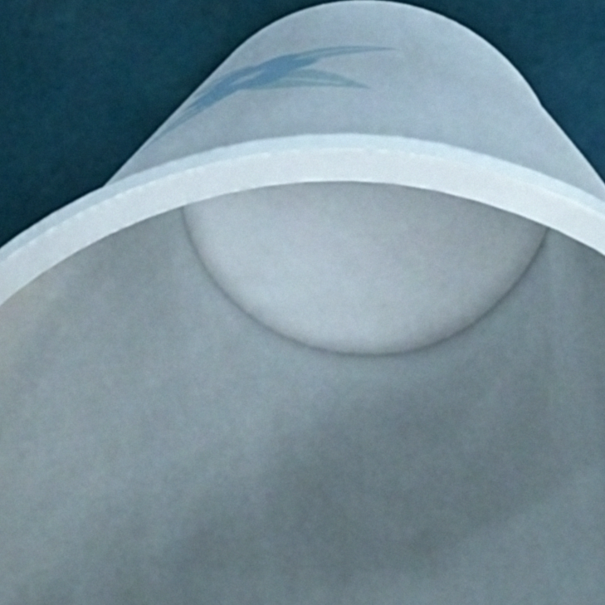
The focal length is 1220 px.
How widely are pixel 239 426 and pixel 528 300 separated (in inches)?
1.72

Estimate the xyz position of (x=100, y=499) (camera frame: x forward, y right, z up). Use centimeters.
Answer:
(13.4, -2.2, -2.1)

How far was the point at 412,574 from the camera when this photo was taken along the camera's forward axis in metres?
0.14

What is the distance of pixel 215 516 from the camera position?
147 millimetres

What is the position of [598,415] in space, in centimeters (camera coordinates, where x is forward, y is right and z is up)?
(14.0, 3.4, -1.3)

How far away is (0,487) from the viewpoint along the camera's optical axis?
0.382ft

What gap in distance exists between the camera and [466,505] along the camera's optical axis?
5.91 inches

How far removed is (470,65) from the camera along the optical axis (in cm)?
13.1

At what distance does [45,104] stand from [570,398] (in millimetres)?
98

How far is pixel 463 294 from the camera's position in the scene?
6.97 inches

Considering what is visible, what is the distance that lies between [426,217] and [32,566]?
77 millimetres

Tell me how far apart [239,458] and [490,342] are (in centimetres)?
4.0

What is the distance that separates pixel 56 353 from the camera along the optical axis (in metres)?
0.13

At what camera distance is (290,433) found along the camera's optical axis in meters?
0.17

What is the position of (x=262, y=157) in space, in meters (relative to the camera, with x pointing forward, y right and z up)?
(0.083, -0.003, 0.010)

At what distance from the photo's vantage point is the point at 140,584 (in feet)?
0.43
